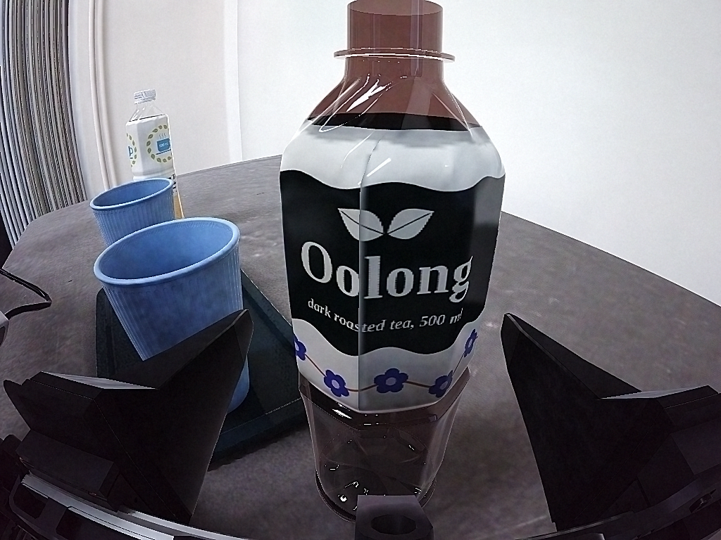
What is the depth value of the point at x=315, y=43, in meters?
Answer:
Around 0.819 m.
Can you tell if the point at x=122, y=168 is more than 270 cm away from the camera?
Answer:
No.
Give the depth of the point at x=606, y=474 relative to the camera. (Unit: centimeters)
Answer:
Around 6.2 cm.
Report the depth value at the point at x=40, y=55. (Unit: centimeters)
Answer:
Around 82.6 cm.
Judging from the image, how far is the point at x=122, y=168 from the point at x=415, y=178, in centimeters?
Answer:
Around 146.5 cm.
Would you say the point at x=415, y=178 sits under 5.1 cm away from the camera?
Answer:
No.
